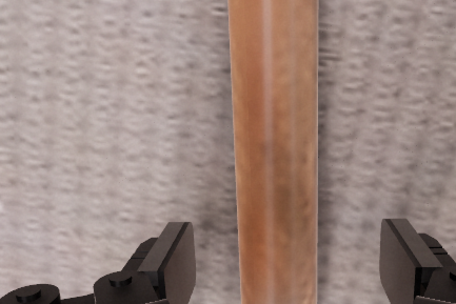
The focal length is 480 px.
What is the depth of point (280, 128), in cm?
13.7
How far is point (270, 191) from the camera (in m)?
0.14
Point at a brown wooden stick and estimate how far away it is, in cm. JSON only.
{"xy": [271, 229], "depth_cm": 14.5}
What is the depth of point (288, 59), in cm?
13.2
